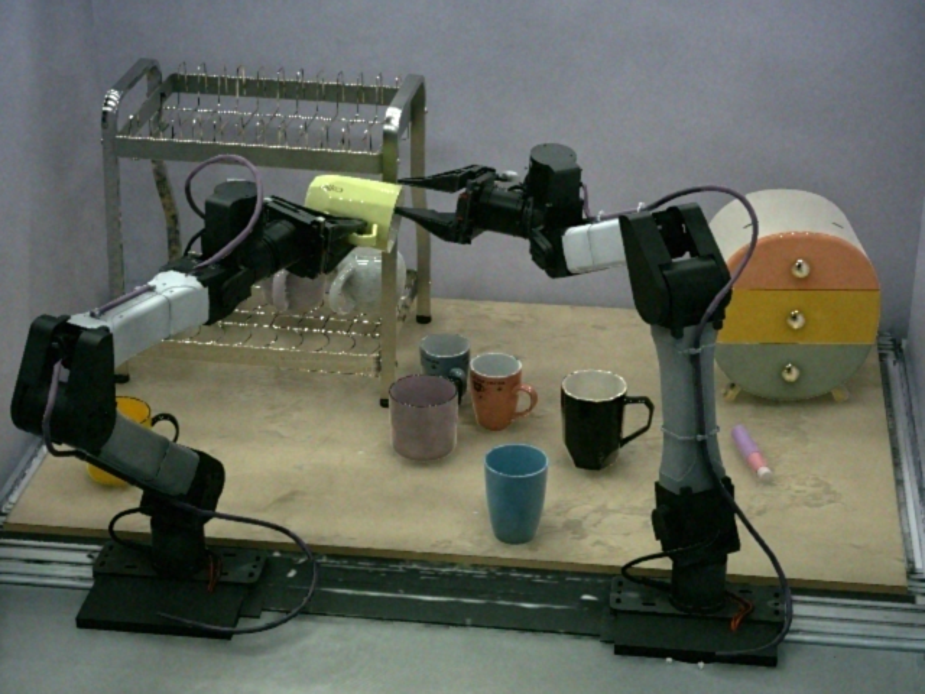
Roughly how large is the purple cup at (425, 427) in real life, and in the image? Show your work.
Real span: about 12.0 cm
Edge pixels: (425, 374), (425, 461)
Span in pixels = 461 - 374 = 87 px
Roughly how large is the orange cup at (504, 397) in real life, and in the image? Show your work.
Real span: about 10.0 cm
Edge pixels: (493, 352), (511, 424)
Span in pixels = sqrt((511 - 493)^2 + (424 - 352)^2) = 74 px
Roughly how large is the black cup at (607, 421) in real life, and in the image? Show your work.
Real span: about 12.3 cm
Edge pixels: (607, 371), (607, 467)
Span in pixels = 467 - 371 = 96 px
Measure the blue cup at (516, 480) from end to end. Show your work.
Real span: about 12.3 cm
Edge pixels: (516, 444), (516, 545)
Span in pixels = 545 - 444 = 101 px
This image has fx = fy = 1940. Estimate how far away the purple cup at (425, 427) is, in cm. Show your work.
Depth = focal length * real span / span in pixels = 1940 * 12.0 / 87 = 267.6 cm
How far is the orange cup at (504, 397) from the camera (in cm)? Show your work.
Depth = focal length * real span / span in pixels = 1940 * 10.0 / 74 = 262.2 cm
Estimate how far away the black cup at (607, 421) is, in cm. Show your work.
Depth = focal length * real span / span in pixels = 1940 * 12.3 / 96 = 248.6 cm
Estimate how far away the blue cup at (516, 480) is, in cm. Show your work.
Depth = focal length * real span / span in pixels = 1940 * 12.3 / 101 = 236.3 cm
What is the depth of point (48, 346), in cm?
201.9
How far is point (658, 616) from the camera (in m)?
2.212
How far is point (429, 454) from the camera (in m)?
2.531
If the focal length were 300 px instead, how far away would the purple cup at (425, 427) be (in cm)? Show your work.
Depth = focal length * real span / span in pixels = 300 * 12.0 / 87 = 41.4 cm
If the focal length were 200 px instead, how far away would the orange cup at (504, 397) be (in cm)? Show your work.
Depth = focal length * real span / span in pixels = 200 * 10.0 / 74 = 27.0 cm
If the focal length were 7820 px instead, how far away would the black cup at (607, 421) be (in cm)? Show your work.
Depth = focal length * real span / span in pixels = 7820 * 12.3 / 96 = 1001.9 cm
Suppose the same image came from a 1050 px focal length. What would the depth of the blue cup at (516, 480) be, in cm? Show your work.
Depth = focal length * real span / span in pixels = 1050 * 12.3 / 101 = 127.9 cm
